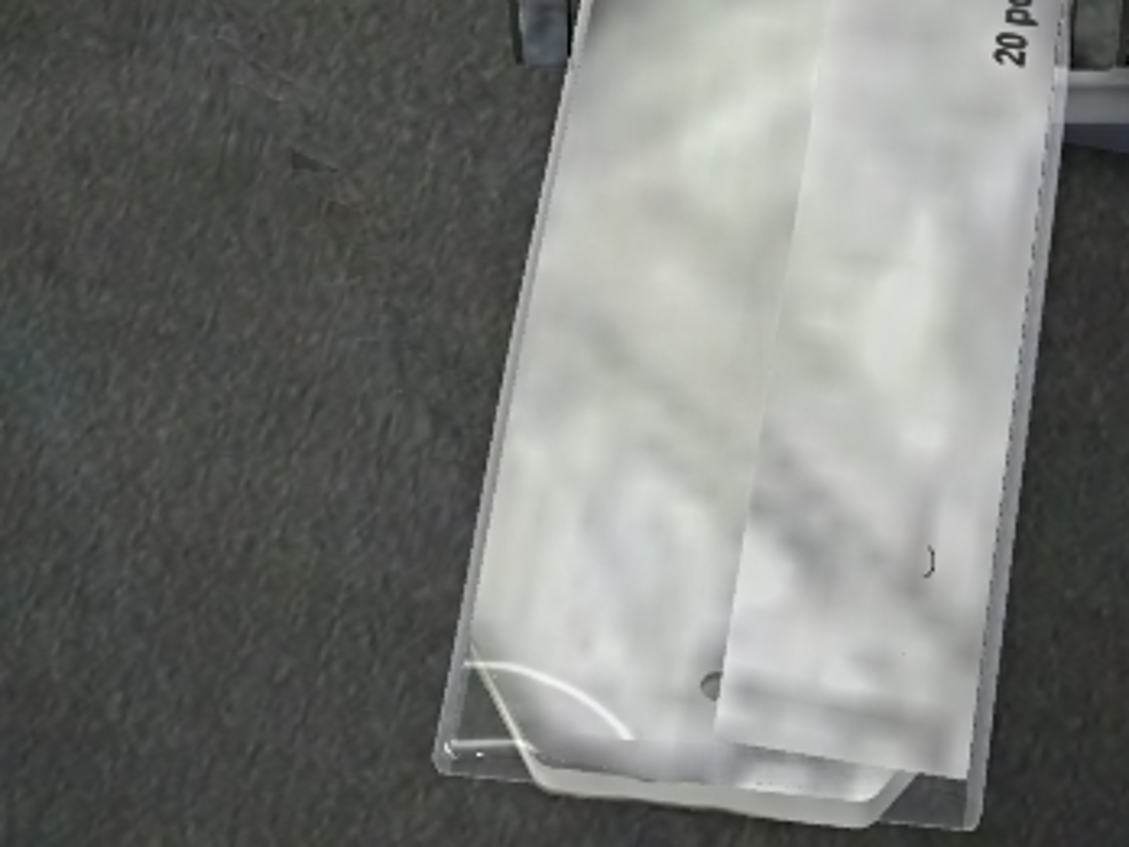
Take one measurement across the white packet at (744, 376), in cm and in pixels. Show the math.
Actual span ≈ 6.7 cm
Endpoints: (510, 348), (1027, 411)
Apparent span = √((1027 - 510)² + (411 - 348)²) = 521 px
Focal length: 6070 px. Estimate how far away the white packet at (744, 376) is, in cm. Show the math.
Depth = focal length · actual span / apparent span = 6070 · 6.7 / 521 = 78.1 cm
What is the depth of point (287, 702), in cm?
86.4
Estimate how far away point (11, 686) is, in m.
0.868
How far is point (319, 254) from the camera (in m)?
0.920
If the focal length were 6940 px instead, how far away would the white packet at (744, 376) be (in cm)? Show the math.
Depth = focal length · actual span / apparent span = 6940 · 6.7 / 521 = 89.2 cm
